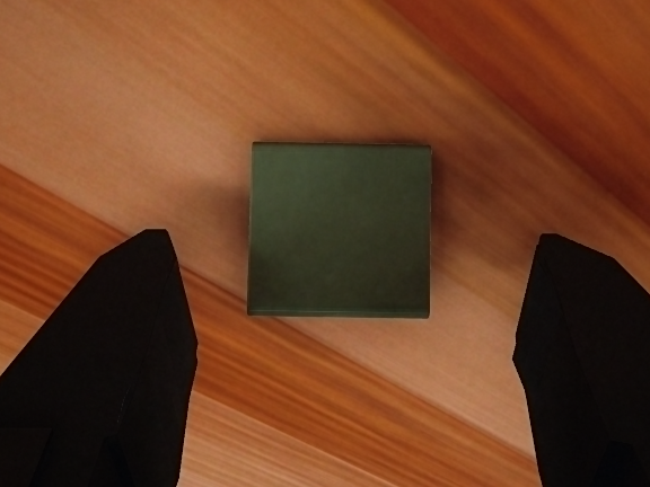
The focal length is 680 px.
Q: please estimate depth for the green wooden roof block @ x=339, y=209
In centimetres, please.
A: Depth: 10.8cm.
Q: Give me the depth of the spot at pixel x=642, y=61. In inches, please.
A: I'd estimate 4.0in.
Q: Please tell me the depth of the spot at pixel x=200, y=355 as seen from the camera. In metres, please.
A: Somewhere near 0.145m.
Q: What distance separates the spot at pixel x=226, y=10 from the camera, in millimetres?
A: Its depth is about 97mm.
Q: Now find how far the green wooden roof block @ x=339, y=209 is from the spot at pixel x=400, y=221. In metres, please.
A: 0.010m or so.
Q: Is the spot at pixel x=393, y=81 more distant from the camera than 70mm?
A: Yep.
